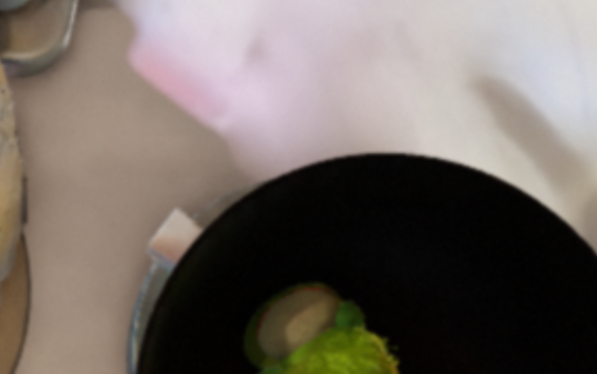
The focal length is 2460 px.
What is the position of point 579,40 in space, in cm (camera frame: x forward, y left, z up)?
(92.2, -10.4, 5.4)

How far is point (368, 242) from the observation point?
2.767 ft

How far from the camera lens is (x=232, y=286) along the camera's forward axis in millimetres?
829

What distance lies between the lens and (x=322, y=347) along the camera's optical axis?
2.693 ft

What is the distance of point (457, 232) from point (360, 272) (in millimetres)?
37

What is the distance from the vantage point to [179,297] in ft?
2.627

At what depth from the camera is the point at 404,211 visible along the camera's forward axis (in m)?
0.833

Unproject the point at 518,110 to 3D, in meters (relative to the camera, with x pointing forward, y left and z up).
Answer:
(0.911, -0.081, 0.028)

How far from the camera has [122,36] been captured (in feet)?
2.919

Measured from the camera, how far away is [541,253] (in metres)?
0.824

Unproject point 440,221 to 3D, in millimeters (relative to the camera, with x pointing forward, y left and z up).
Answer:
(835, -48, -12)

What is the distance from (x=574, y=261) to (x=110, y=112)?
0.180m

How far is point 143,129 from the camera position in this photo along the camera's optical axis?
2.897ft

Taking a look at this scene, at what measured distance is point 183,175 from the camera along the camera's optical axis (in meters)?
0.882

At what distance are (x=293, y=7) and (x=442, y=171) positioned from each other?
125 mm
